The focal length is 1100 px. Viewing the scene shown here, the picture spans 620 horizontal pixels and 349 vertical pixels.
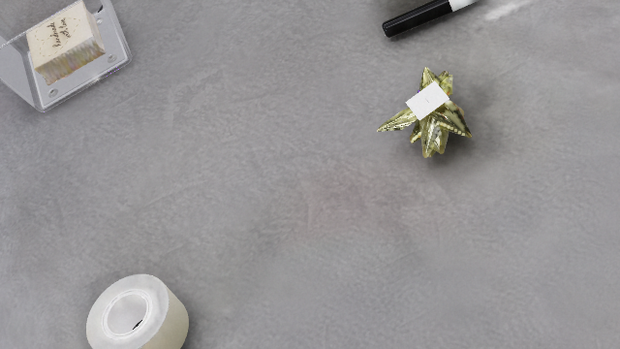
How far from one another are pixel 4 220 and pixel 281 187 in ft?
0.702

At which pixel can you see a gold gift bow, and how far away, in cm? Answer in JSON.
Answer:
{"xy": [423, 106], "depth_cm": 62.9}

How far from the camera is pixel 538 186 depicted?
60.3 centimetres

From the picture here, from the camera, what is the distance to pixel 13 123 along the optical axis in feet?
2.712

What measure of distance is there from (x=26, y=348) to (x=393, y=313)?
0.241 metres

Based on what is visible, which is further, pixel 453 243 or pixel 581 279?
pixel 453 243

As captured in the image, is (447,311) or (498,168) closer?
(447,311)

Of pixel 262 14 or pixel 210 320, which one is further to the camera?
pixel 262 14

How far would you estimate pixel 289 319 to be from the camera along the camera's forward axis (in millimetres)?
615

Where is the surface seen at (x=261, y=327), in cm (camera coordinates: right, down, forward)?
(-2.8, 8.6, 61.9)

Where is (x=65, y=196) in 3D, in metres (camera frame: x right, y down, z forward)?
(-0.168, 0.015, 0.753)

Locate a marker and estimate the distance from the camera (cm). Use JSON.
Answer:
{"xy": [395, 28], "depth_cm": 71.0}

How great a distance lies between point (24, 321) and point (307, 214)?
195 mm

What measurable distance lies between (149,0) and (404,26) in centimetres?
23.8

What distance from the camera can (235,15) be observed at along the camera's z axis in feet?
2.624

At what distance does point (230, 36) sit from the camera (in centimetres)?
78.8

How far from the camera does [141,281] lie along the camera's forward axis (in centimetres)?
64.1

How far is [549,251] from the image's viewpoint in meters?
0.575

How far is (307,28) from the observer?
29.90 inches
